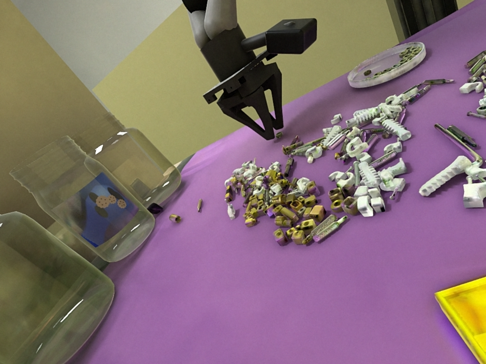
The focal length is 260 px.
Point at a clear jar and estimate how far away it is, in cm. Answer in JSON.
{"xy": [111, 231], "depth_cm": 32.1}
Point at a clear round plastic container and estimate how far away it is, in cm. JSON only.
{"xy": [356, 75], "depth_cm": 37.4}
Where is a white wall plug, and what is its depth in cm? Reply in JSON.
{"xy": [359, 117], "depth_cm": 25.8}
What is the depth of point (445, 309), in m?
0.098
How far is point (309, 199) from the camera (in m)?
0.206
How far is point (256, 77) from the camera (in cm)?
30.8
